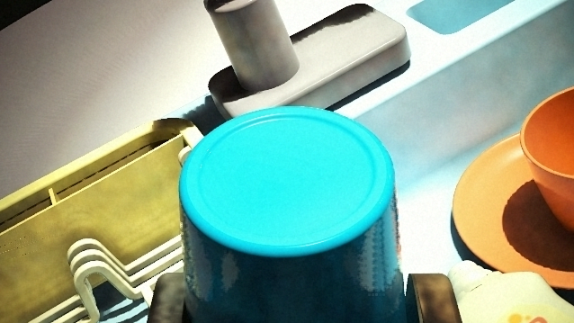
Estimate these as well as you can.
camera to the spot at pixel (267, 184) longer than camera to the spot at pixel (22, 296)?
A) No B) Yes
A)
So how far away from us is the spot at pixel (237, 312) in this picture?
A) 4 cm B) 6 cm C) 9 cm
C)
distance from camera to the spot at pixel (456, 117)?
A) 31 cm B) 92 cm C) 53 cm D) 158 cm
A)
How far back from the lens is the spot at pixel (169, 141)?
A) 30 cm B) 15 cm
A)
